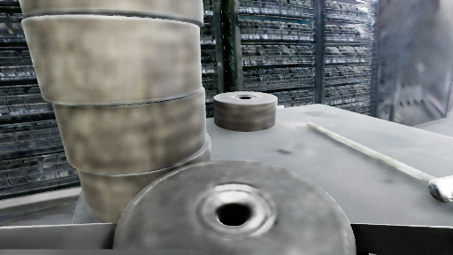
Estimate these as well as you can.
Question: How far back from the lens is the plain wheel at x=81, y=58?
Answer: Roughly 0.101 m from the viewpoint.

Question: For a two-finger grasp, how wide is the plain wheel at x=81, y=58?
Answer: Close to 0.041 m.

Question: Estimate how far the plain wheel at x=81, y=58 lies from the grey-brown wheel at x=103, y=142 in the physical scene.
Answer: ~0.043 m

